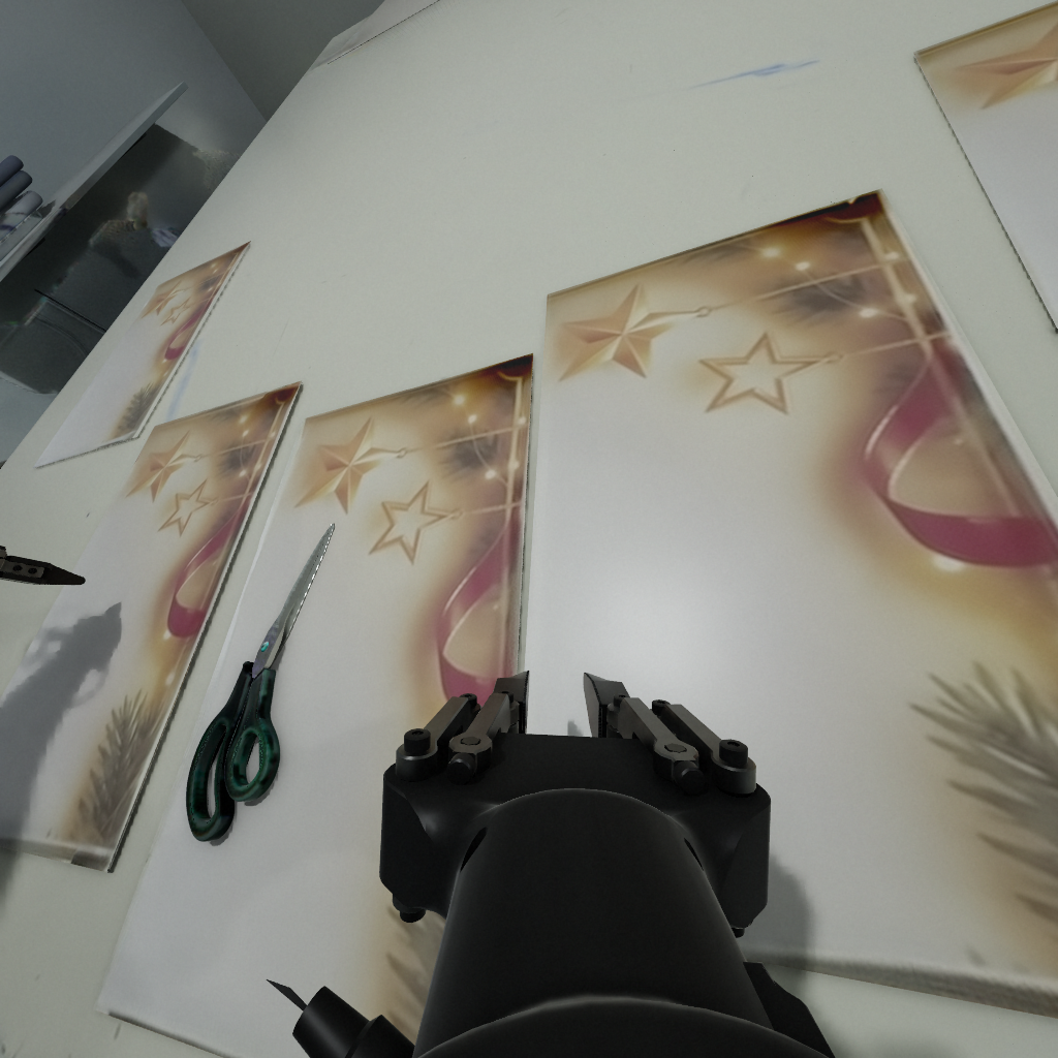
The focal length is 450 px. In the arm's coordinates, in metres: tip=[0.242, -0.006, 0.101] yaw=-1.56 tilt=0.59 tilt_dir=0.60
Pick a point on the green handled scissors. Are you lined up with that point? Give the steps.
Green handled scissors: pixel (253, 680)
Spot straight below the gripper: (583, 693)
Offset right in the image ≈ -0.259 m
Offset up in the image ≈ 0.014 m
Image right, in the arm's axes = (cos(yaw), sin(yaw)) = (cos(-1.56), sin(-1.56)) = (0.011, -1.000)
Image up, in the arm's axes = (-sin(yaw), cos(yaw)) = (1.000, 0.011)
Move = offset right × image right + offset up × image up = -0.259 × (0.011, -1.000) + 0.014 × (1.000, 0.011) = (0.011, 0.259) m
Target = tip + move = (0.242, -0.006) + (0.011, 0.259) = (0.253, 0.253) m
Length of the move = √(0.011² + 0.259²) = 0.259 m
Lined up (within 0.02 m)? 0.259 ≥ 0.02, so no
